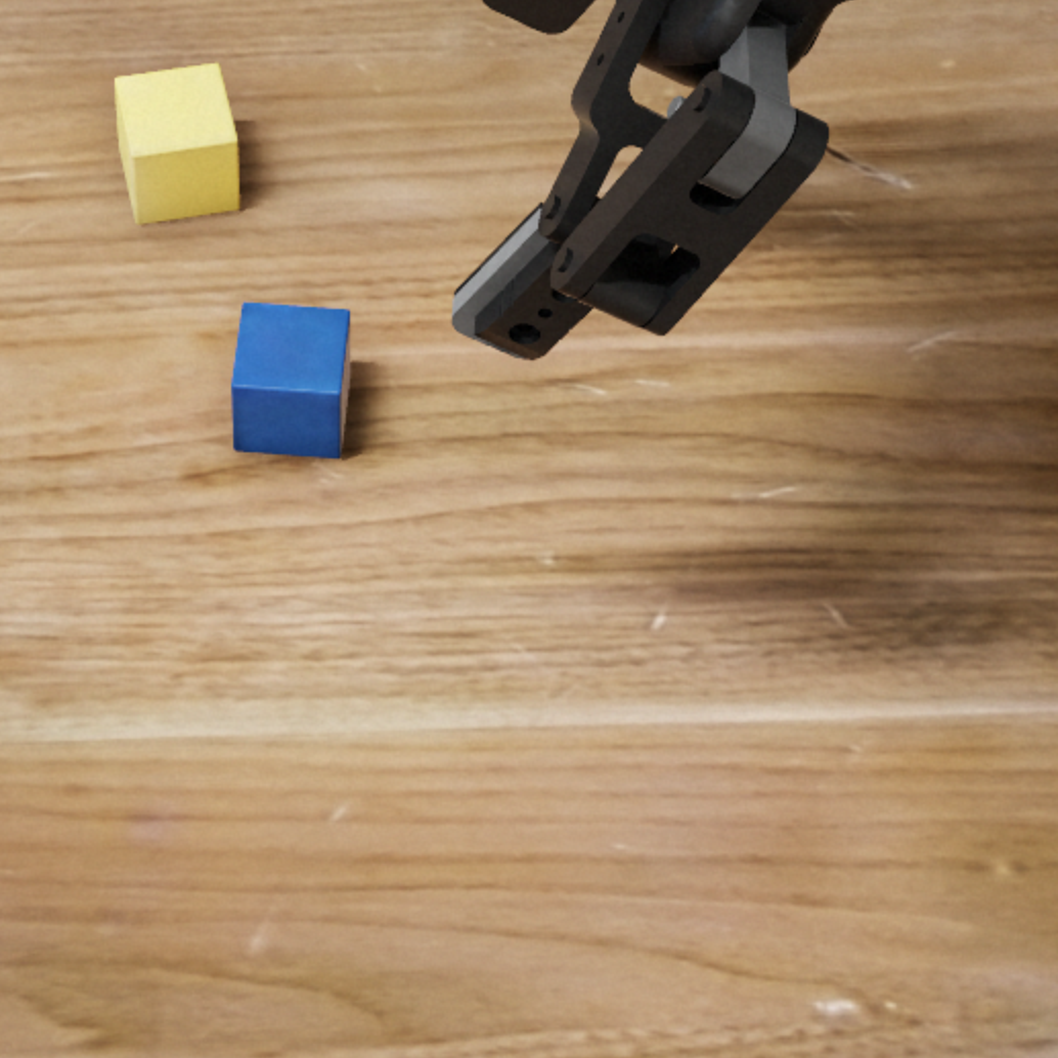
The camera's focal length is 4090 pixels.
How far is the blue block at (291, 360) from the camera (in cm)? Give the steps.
Actual size ≈ 3.5 cm
Edge pixels: (285, 453), (296, 305)
Apparent size = sqrt((296 - 285)^2 + (453 - 305)^2) = 148 px
Depth = focal length * actual size / apparent size = 4090 * 3.5 / 148 = 96.7 cm
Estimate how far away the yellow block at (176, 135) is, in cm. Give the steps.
Actual size ≈ 3.6 cm
Edge pixels: (167, 70), (188, 216)
Apparent size = sqrt((188 - 167)^2 + (216 - 70)^2) = 148 px
Depth = focal length * actual size / apparent size = 4090 * 3.6 / 148 = 99.5 cm
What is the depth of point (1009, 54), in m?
1.031
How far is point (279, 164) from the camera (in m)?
1.008
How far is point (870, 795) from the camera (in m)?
0.905
